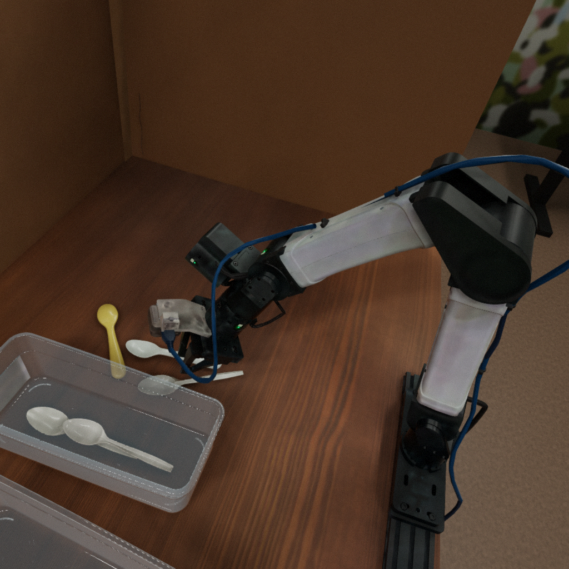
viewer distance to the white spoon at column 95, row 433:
65.1 cm
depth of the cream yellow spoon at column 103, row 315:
79.4 cm
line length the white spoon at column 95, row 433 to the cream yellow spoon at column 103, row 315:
21.6 cm
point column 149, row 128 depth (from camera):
109.4 cm
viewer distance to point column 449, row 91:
87.1 cm
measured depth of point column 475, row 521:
140.5 cm
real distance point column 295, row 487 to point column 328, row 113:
70.6 cm
